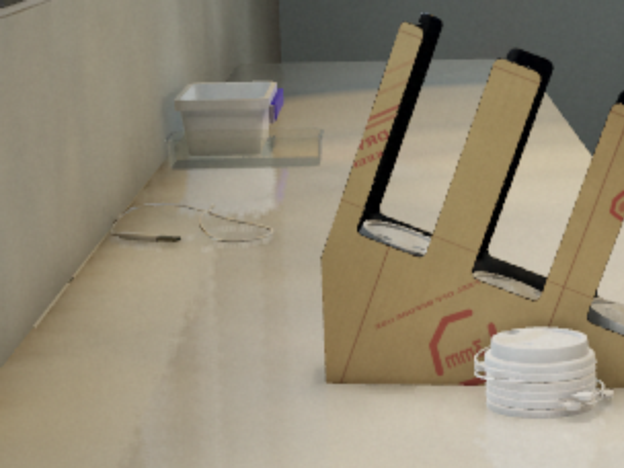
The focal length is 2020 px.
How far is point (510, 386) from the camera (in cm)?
160.7
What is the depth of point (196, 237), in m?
2.433
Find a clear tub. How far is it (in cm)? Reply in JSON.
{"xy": [239, 144], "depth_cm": 298.4}
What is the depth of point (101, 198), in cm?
243.0
